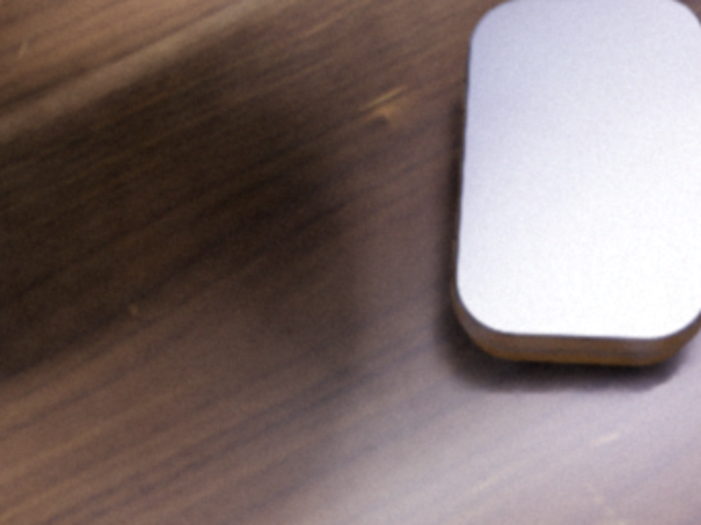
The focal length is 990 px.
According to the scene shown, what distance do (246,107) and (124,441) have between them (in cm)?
10.4

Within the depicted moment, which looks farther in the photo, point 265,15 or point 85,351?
point 265,15

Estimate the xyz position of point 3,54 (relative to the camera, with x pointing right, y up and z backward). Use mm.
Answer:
(-111, 66, -319)

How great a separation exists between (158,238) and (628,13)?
0.14 meters

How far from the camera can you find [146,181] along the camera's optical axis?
29.3 centimetres

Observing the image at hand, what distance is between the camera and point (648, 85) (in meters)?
0.25

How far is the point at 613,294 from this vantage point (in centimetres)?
23.4

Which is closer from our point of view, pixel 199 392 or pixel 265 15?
pixel 199 392

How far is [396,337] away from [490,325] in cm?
3.5

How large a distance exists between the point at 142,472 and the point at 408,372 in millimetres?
76

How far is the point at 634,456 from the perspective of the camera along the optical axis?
0.24 metres

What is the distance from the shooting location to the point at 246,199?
285 millimetres

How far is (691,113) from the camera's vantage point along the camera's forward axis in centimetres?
24.7

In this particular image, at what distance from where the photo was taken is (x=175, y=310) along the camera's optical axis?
277 millimetres

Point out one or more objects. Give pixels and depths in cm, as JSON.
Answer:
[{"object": "flat grey box", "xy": [595, 189], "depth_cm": 24.4}]

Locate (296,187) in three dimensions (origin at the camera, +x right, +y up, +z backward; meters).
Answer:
(-0.016, 0.021, -0.284)

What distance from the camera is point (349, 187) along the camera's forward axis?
28.1cm

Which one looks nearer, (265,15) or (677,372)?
(677,372)
